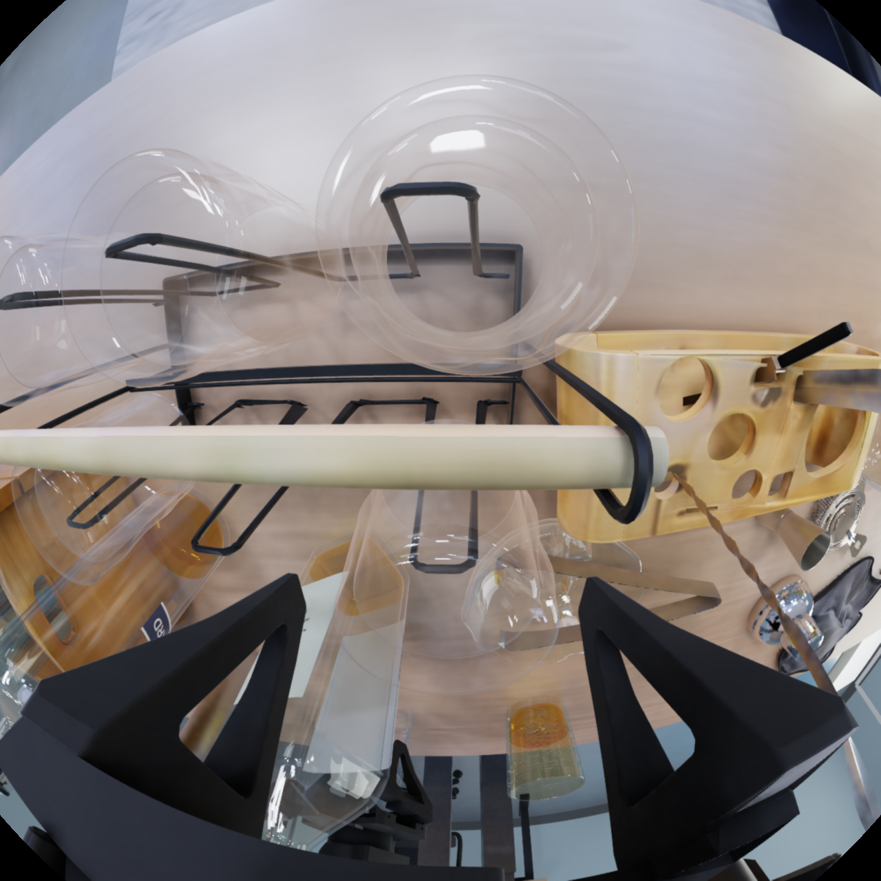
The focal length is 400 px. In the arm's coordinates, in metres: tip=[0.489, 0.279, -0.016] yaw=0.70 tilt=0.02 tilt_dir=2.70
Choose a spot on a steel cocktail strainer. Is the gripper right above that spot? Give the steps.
Steel cocktail strainer: at (846, 525)
Spot straight below the gripper: (441, 589)
Error right in the picture ~ 0.416 m
Error up in the picture ~ -0.097 m (measured parallel to the ground, though from here the point appears above the landing spot)
Picture right, in the arm's axes = (cos(yaw), sin(yaw)) = (cos(0.70), sin(0.70)) = (0.765, 0.644)
Picture up, in the arm's axes = (-sin(yaw), cos(yaw)) = (-0.644, 0.765)
Move = error right * picture right + error up * picture up = 0.416 * (0.765, 0.644) + (-0.097) * (-0.644, 0.765) = (0.381, 0.194) m
Goal = tip + move = (0.489, 0.279) + (0.381, 0.194) = (0.870, 0.473) m
Distance to move = sqrt(0.381**2 + 0.194**2) = 0.428 m
Lined up (within 0.02 m)? 0.428 >= 0.02, so no
